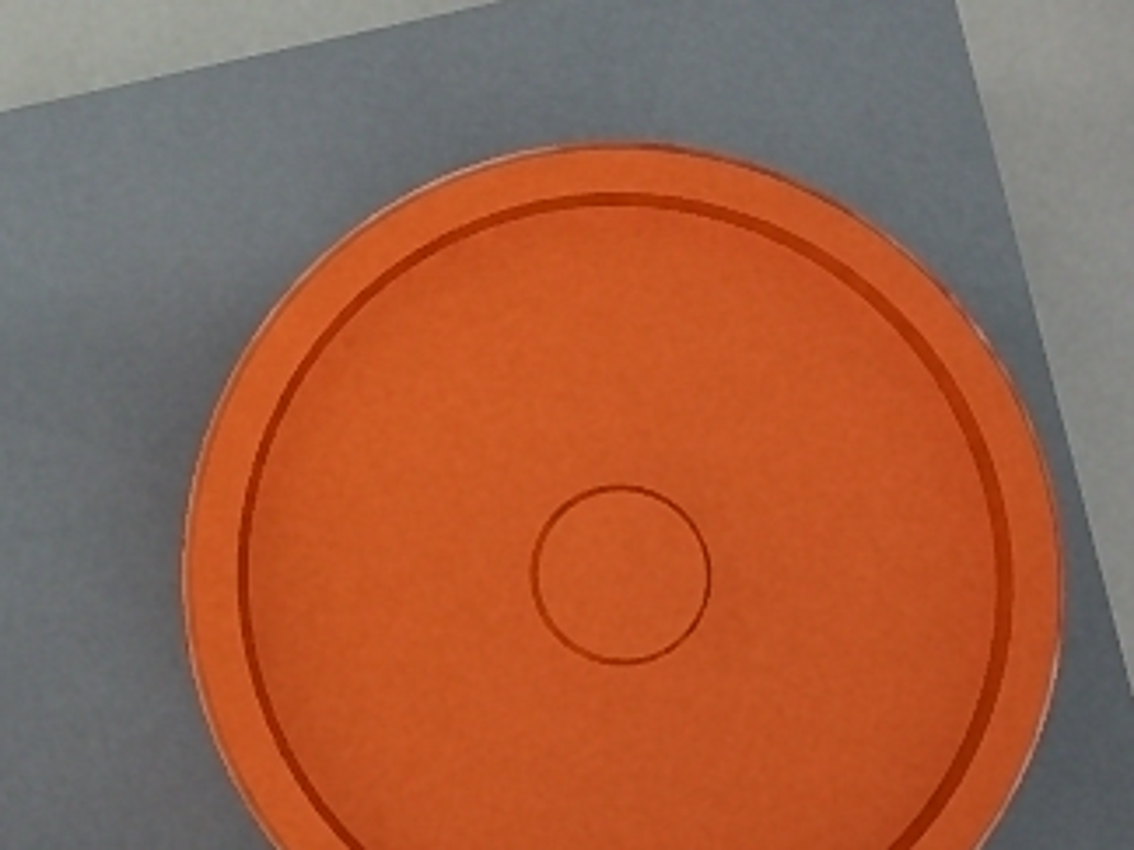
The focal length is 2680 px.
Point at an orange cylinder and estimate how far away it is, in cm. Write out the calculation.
Location: (607, 666)
Endpoints: (182, 584), (1064, 584)
Apparent size = 1064 - 182 = 882 px
True size ≈ 4.8 cm
Distance from the camera = focal length · true size / apparent size = 2680 · 4.8 / 882 = 14.6 cm
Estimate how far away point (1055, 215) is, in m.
0.297
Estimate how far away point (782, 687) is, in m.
0.147
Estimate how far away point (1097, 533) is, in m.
0.293
